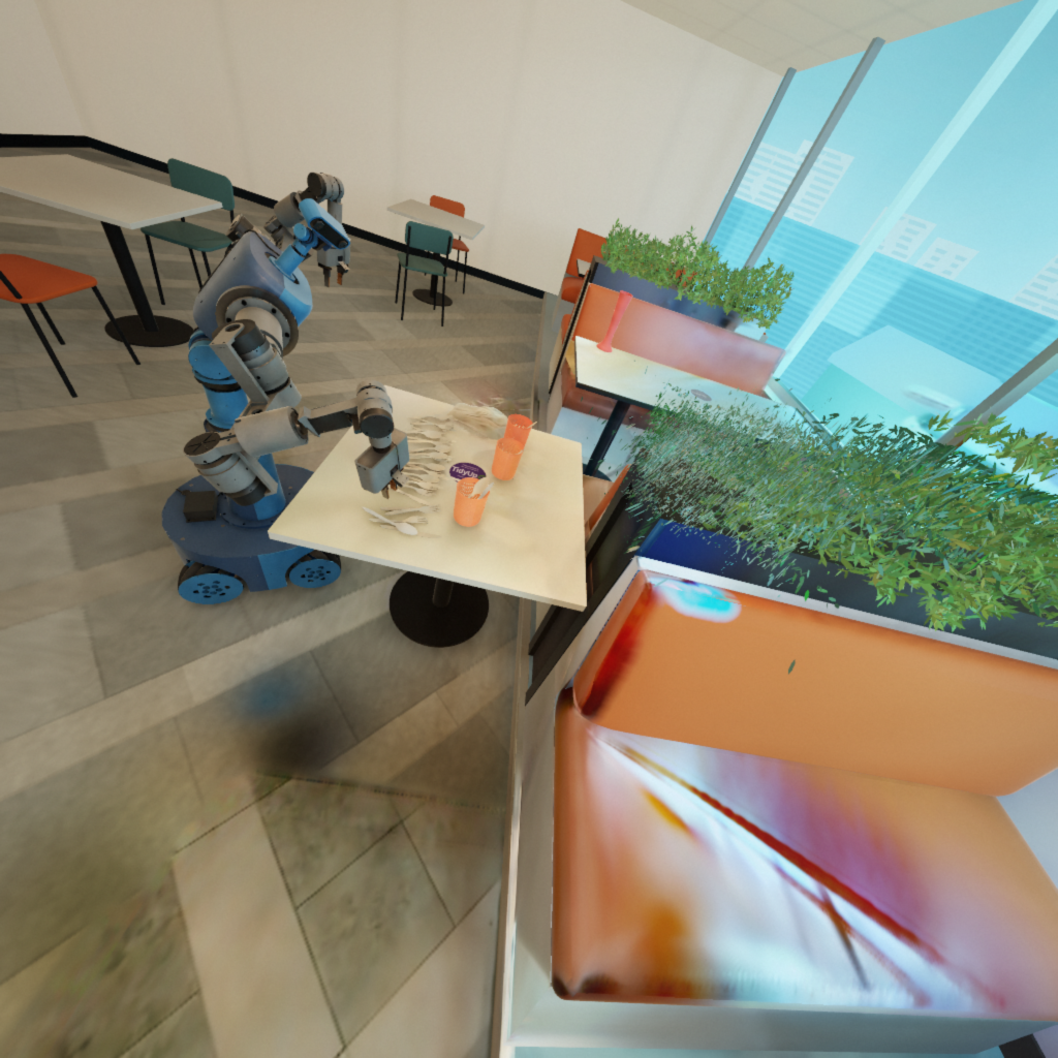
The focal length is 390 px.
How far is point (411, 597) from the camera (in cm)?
171.6
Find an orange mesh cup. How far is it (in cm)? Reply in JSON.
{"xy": [467, 517], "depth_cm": 105.8}
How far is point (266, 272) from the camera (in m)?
0.92
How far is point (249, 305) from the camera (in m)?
0.90
